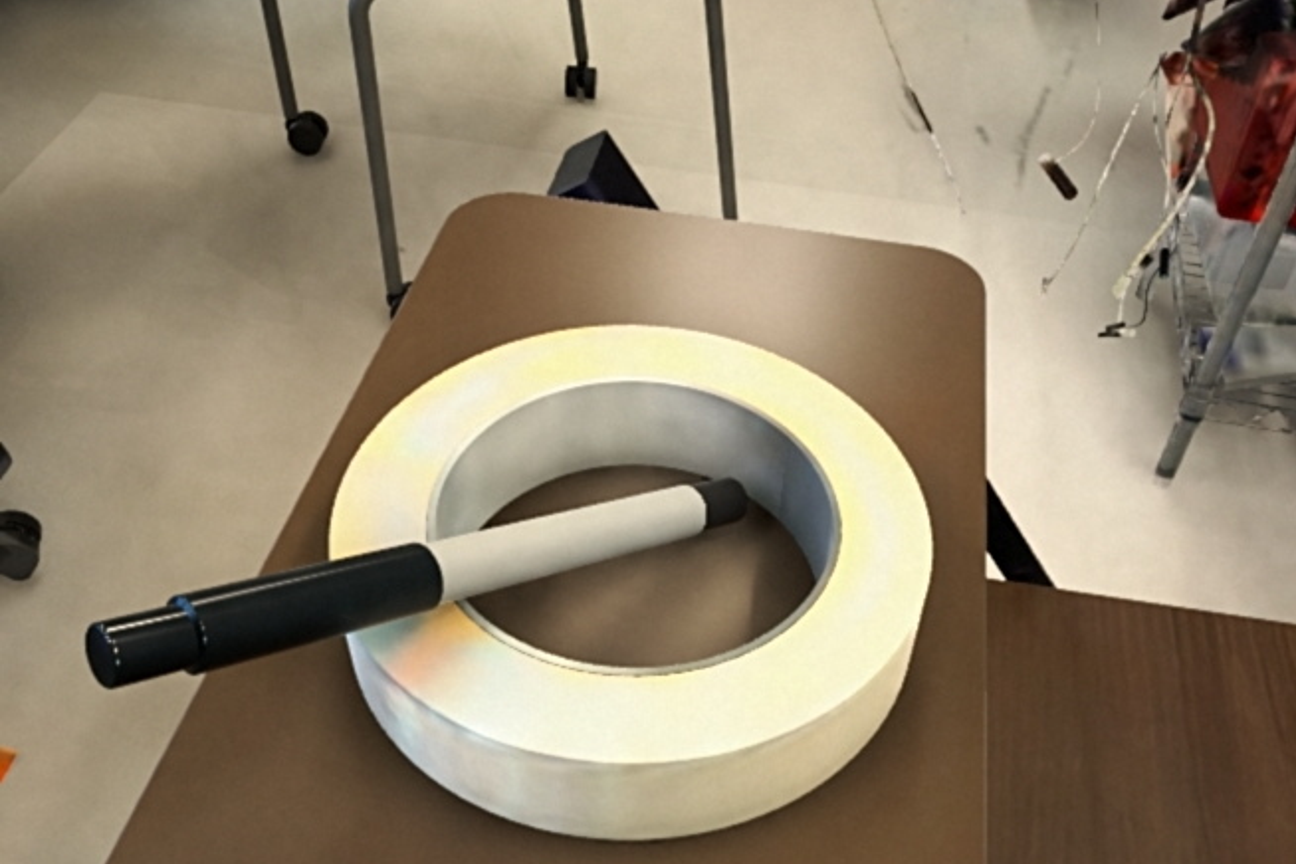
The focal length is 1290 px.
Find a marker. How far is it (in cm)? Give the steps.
Pixel: (593, 543)
Edge pixels: (583, 507), (596, 562)
Span in the image = √((596 − 583)² + (562 − 507)²) = 57 px
Real span ≈ 1.1 cm
Distance from the camera = focal length × real span ÷ span in the image = 1290 × 1.1 ÷ 57 = 24.9 cm
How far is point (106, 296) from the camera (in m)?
1.643
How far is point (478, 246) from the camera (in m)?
0.340
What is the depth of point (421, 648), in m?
0.217
